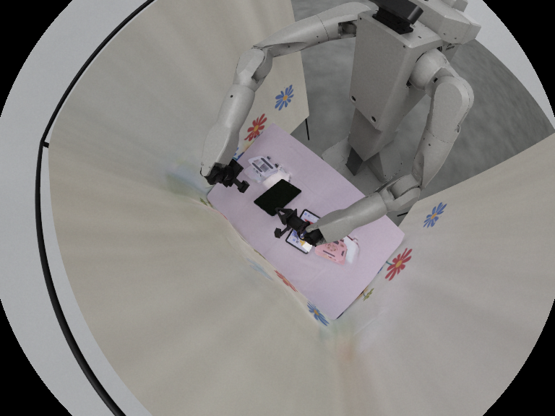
The camera is separated from the large black tablet seen at [279, 193] by 0.985 m.
Depth-wise, the point at [420, 128] exceeds the point at [410, 102] by 1.058 m.
In this image, the depth of the white tablet stand seen at [259, 175] is roughly 1.130 m.
As for the point at [436, 71] and the point at [420, 166], the farther away is the point at [420, 166].
The range from the camera to the point at [439, 146] is 0.460 m.
